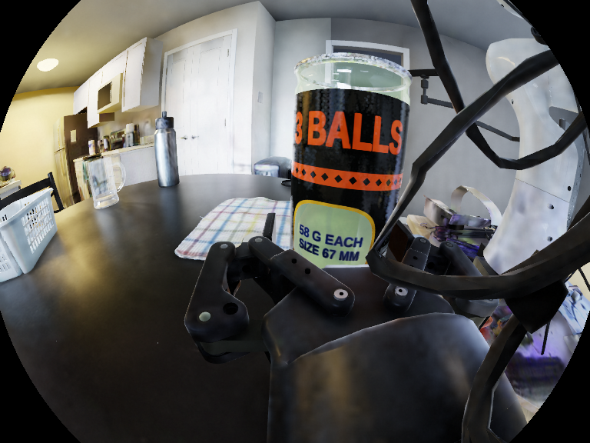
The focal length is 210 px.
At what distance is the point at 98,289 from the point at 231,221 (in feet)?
0.90

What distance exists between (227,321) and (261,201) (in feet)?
1.52

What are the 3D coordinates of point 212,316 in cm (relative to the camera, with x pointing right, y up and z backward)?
(-2.9, -3.4, -6.6)

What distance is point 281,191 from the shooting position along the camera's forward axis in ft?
2.06

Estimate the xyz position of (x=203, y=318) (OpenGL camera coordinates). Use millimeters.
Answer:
(-32, -34, -64)

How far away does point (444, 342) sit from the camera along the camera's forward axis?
32mm

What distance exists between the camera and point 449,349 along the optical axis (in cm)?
3.0

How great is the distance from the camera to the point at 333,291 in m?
0.08

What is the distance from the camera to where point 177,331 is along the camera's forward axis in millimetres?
170

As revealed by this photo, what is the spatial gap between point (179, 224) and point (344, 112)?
40.8 centimetres

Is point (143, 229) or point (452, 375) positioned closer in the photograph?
point (452, 375)

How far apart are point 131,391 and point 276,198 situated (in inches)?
20.32

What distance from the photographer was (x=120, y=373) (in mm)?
108

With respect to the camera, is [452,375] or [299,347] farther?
[299,347]

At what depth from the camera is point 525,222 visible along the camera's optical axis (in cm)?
17.0

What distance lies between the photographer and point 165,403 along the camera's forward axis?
0.10 meters

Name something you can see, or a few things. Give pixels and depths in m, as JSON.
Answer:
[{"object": "white plastic basket", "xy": [54, 225], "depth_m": 0.300}, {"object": "gray water bottle", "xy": [167, 164], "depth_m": 0.637}, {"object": "clear glass mug", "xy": [98, 172], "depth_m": 0.430}]
